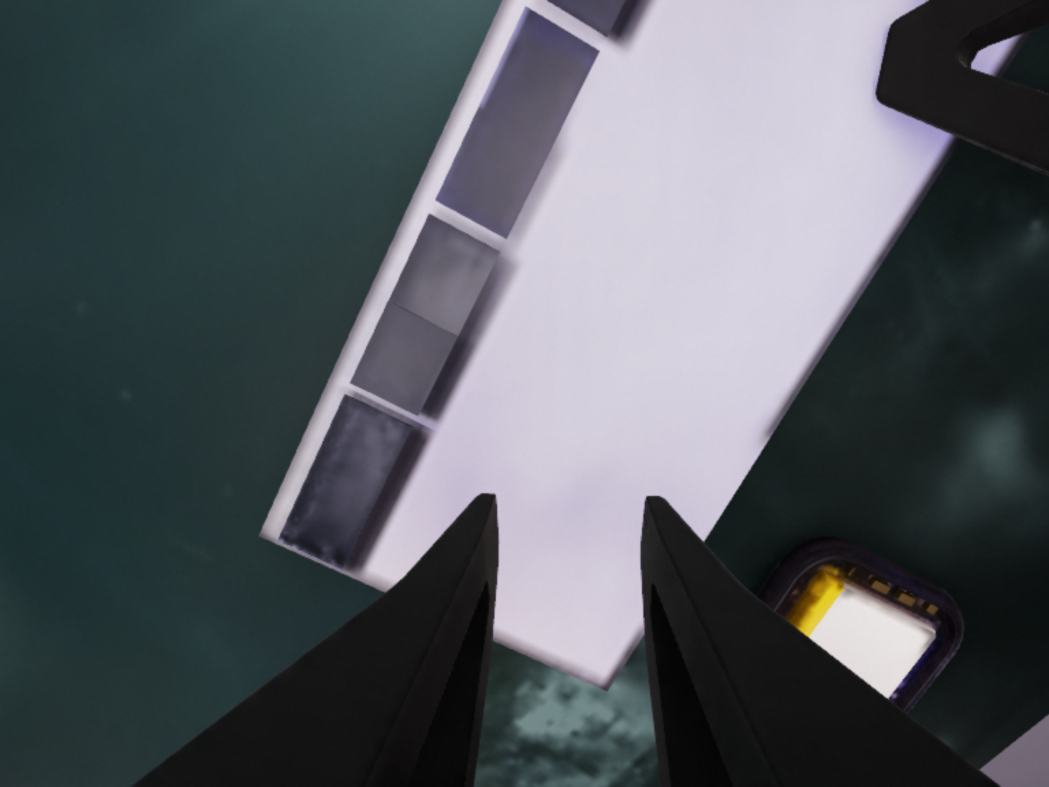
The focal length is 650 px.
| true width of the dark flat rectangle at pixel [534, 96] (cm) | 1.6 |
